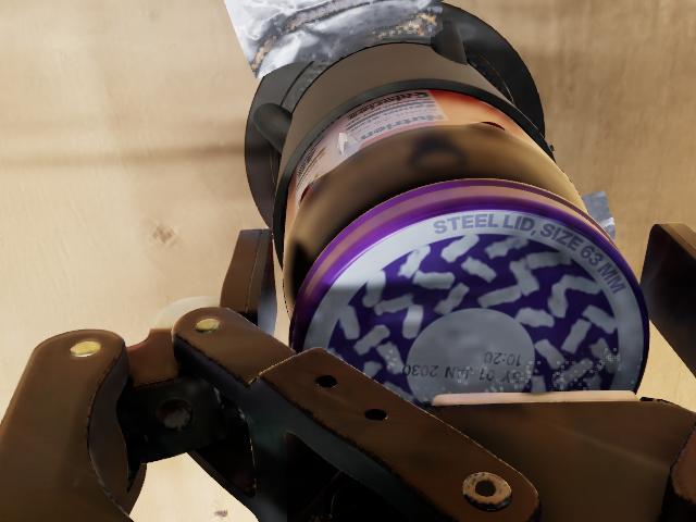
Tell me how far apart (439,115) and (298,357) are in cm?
7.5

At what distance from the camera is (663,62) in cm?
24.1

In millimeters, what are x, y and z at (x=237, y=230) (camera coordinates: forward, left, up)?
(260, 41, 11)

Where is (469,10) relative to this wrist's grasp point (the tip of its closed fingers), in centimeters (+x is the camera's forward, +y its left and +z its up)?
(5.7, -1.5, 7.8)

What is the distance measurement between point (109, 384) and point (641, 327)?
3.55 inches

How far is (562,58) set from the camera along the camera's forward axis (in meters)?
0.239

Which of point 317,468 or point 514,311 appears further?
point 514,311

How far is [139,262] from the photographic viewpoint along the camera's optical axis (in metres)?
0.263

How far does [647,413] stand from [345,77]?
0.432 ft

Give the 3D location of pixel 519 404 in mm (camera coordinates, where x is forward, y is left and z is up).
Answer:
(99, -24, -20)

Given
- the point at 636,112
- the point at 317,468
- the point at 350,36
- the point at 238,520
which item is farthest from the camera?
the point at 238,520

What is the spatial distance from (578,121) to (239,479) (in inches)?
7.40

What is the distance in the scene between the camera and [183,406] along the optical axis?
12.0 cm

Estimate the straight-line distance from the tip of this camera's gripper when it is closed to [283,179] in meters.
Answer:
0.046

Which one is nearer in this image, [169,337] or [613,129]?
[169,337]

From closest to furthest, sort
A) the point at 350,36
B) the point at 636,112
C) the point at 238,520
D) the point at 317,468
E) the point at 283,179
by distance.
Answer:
the point at 317,468
the point at 283,179
the point at 350,36
the point at 636,112
the point at 238,520

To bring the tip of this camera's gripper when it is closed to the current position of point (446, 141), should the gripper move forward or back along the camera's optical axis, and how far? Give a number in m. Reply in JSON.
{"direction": "back", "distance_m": 0.035}

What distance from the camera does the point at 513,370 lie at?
130 millimetres

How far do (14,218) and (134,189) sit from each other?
0.045 meters

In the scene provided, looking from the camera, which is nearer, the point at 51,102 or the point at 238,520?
the point at 51,102

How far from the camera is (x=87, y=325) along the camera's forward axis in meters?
0.274

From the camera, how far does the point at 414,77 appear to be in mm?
174

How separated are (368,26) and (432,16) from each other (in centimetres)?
2.1

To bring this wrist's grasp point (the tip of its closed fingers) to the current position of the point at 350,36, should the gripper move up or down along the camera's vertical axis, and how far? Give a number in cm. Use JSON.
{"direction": "up", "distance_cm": 6.8}

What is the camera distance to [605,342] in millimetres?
127

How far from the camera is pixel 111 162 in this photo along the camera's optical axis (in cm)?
24.6

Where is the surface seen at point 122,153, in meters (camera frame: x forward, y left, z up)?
(0.245, 0.079, 0.037)
